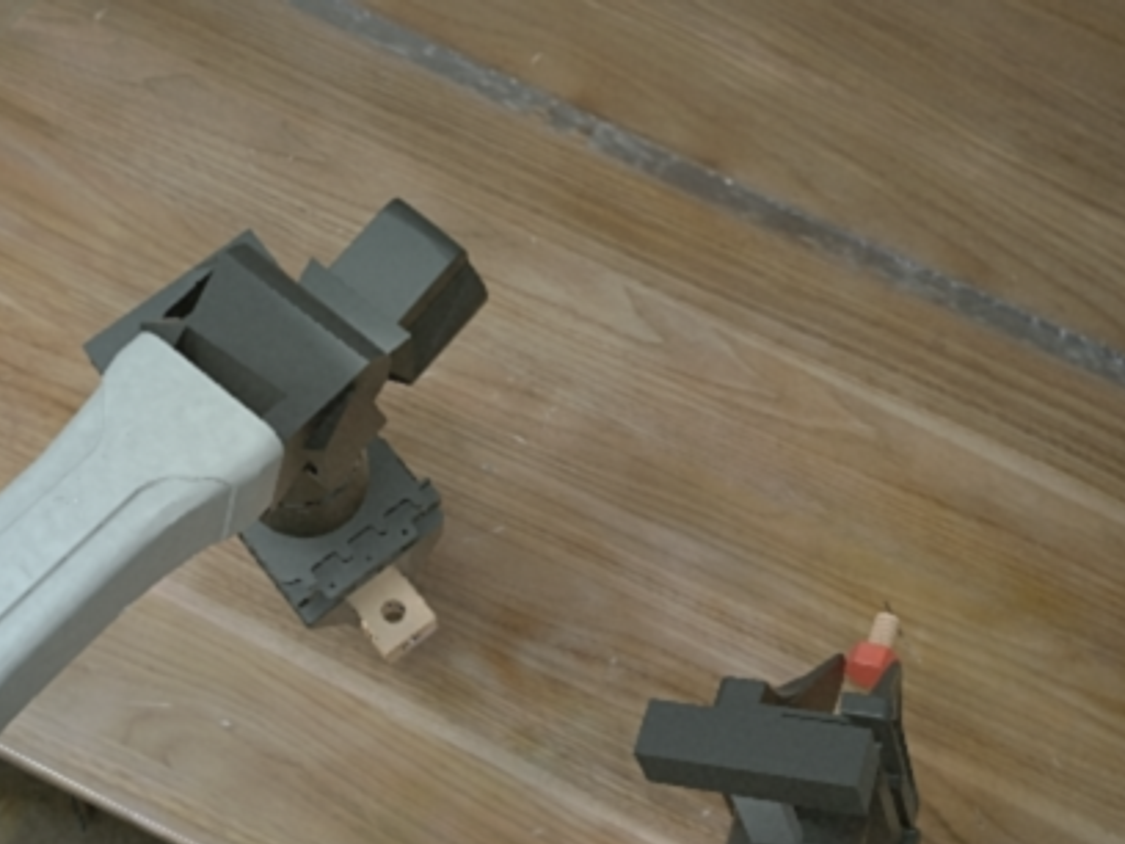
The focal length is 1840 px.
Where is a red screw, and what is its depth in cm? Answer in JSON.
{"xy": [864, 657], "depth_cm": 87.5}
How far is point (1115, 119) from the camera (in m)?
1.108
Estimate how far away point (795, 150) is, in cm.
108.1
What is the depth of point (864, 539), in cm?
101.3
